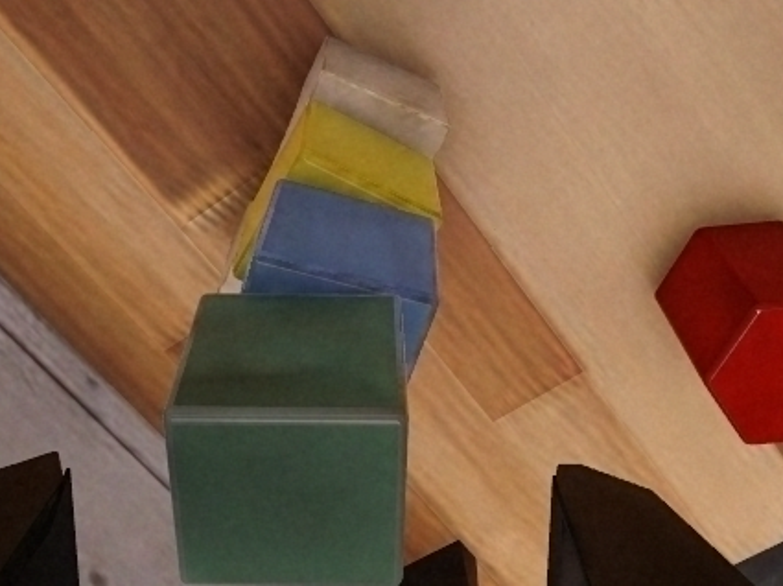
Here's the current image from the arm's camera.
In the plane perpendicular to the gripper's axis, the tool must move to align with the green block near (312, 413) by 0.0 centimetres to the right and 1.3 centimetres up.
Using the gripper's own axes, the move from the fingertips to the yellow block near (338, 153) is 0.3 centimetres to the right, 3.5 centimetres up and 6.6 centimetres forward.
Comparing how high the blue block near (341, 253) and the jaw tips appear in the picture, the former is higher.
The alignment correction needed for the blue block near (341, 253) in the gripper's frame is 0.4 centimetres to the right and 2.4 centimetres up.
